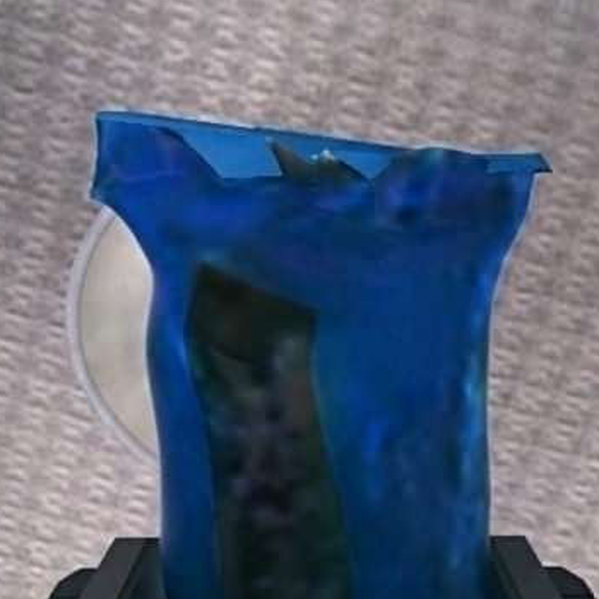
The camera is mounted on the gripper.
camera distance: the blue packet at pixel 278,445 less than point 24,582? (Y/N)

Y.

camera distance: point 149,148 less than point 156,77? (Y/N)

Y.

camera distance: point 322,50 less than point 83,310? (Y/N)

N.

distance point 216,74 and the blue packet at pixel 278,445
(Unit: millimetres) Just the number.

155

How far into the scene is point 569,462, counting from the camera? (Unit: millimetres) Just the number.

267

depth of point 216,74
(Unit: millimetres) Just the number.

253

